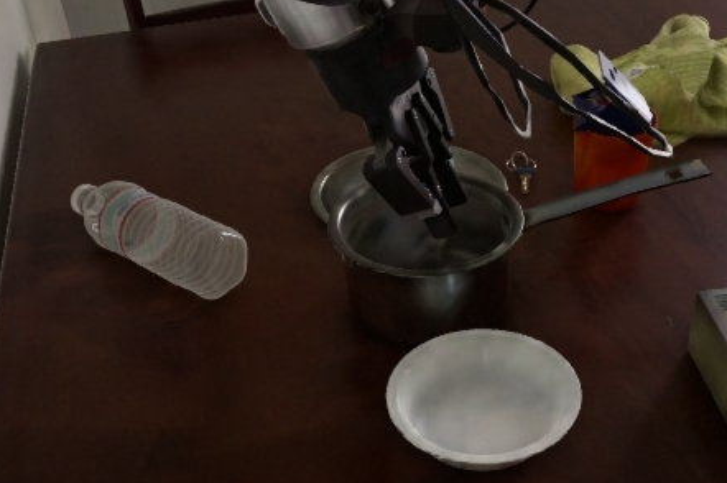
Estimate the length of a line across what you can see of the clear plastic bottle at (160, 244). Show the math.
Actual size ~ 6.0 cm
Edge pixels: (149, 269), (179, 205)
Size in the image = sqrt((179 - 149)**2 + (269 - 205)**2) = 71 px
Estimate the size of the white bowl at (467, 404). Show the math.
Actual size ~ 13.4 cm
Edge pixels: (386, 399), (580, 399)
Size in the image = 580 - 386 = 194 px
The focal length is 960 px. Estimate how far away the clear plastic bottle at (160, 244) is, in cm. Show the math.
Distance from the camera = focal length * actual size / size in the image = 960 * 6.0 / 71 = 81.1 cm
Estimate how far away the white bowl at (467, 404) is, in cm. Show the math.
Distance from the camera = focal length * actual size / size in the image = 960 * 13.4 / 194 = 66.3 cm
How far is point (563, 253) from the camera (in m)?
0.855
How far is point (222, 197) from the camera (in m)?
0.948
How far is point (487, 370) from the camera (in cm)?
72.0
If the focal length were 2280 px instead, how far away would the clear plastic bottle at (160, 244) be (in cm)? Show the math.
Distance from the camera = focal length * actual size / size in the image = 2280 * 6.0 / 71 = 192.7 cm
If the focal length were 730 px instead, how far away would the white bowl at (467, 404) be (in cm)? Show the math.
Distance from the camera = focal length * actual size / size in the image = 730 * 13.4 / 194 = 50.4 cm
